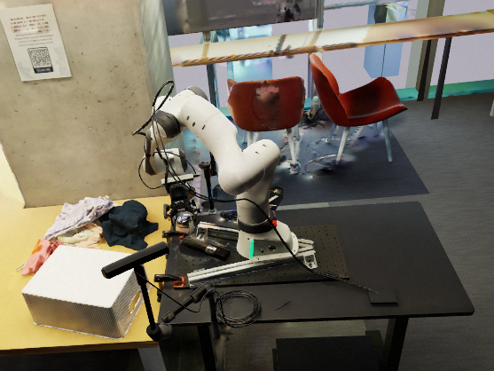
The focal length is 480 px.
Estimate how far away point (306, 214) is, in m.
1.96
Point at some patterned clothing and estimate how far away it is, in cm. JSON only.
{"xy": [77, 215], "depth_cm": 214.5}
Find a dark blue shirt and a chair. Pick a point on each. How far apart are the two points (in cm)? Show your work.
Dark blue shirt: pixel (129, 225), depth ≈ 205.0 cm
Chair: pixel (284, 107), depth ≈ 343.8 cm
Offset in the image plane ≈ 127.1 cm
Depth offset = 343.8 - 205.0 = 138.8 cm
Total distance = √(offset in the image plane² + depth offset²) = √(127.1² + 138.8²) = 188.2 cm
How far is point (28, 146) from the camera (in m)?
2.22
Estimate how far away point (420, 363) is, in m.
2.30
